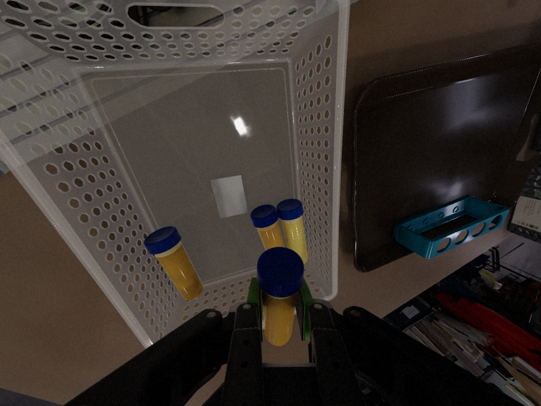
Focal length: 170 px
Measure how far the blue test tube rack @ <422, 220> and the white plastic basket @ <233, 144> are from each other. Answer: Approx. 37.3 centimetres
Would you say pixel <35, 310> or pixel <535, 225> is farther from the camera? Answer: Pixel <535, 225>
Please compute the straight-line distance between pixel <535, 225> and pixel <293, 310>. Answer: Approx. 63.8 centimetres
Quick one: depth of the white plastic basket @ <233, 144>? Answer: Approx. 18.5 centimetres
Estimate how far from the lens the dark brown tray @ <432, 119> is. Answer: Approx. 24.5 centimetres
How far off is the blue test tube rack @ <422, 220> from whoever took this picture? Answer: Approx. 32.0 centimetres
